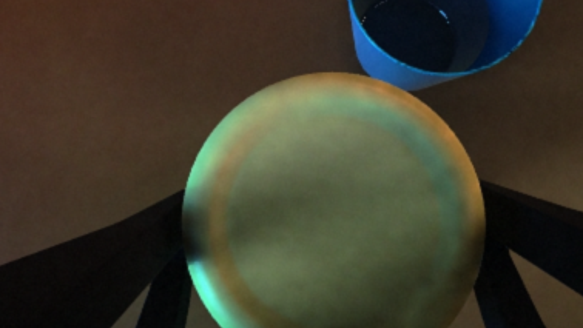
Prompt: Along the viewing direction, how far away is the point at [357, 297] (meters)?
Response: 0.098 m from the camera.

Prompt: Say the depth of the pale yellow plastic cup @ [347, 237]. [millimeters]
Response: That's 99 mm.

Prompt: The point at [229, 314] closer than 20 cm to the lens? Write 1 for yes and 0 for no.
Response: 1

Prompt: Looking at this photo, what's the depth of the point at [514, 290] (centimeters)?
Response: Looks like 11.5 cm.

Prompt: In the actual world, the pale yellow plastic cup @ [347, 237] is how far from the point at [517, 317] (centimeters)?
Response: Approximately 4.0 cm.

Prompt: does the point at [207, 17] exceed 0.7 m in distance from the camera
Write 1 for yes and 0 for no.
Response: 0

